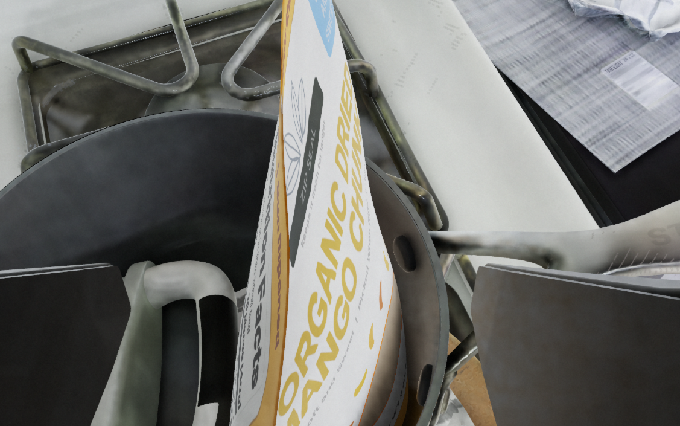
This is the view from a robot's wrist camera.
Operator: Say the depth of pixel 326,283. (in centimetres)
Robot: 14 cm
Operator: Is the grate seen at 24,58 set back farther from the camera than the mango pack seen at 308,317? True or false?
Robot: true
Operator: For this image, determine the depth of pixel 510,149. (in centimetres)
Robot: 39 cm
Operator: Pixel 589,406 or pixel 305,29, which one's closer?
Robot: pixel 589,406
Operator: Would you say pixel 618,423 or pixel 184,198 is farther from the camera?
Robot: pixel 184,198
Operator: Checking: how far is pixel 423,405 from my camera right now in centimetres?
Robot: 21 cm
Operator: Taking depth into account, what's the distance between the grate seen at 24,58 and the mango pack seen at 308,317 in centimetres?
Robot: 37 cm
